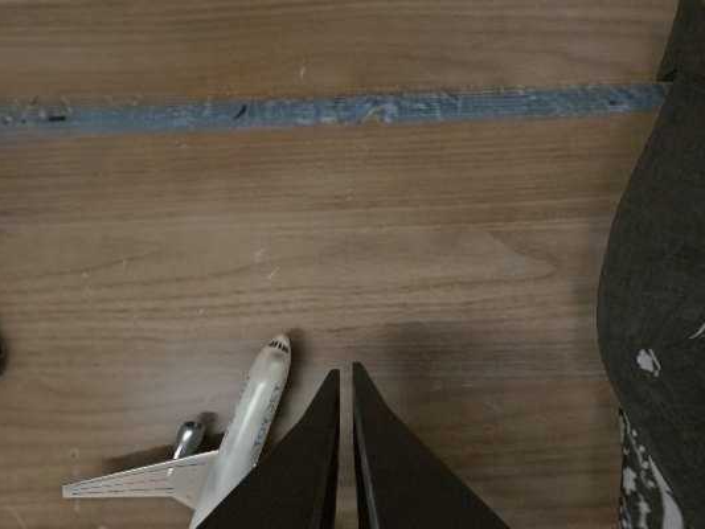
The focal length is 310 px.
**checking depth order, the toy plane near column 233, row 459 or pixel column 408, row 279 nearer the camera?**
toy plane near column 233, row 459

**What is the depth value of pixel column 474, row 159? Answer in centimetres. Just the number.**
17.8

**What depth would a depth sensor at the camera report for pixel column 372, row 151? Answer in centimetres. Just the number.**
18.0

**how far away is pixel column 312, row 267 from pixel column 408, row 279
Answer in centimetres. Just the number.**
5.2

**Is the camera more than 7 centimetres away from pixel column 32, row 304?**
Yes.

**What's the length of the vector from pixel column 372, row 151 to the toy plane near column 233, row 459? Answer in centimetres. Just the number.**
16.8

**Tell me how far into the scene pixel column 332, row 143 sits, measured from the camera. Answer in centimetres. Just the number.**
18.2

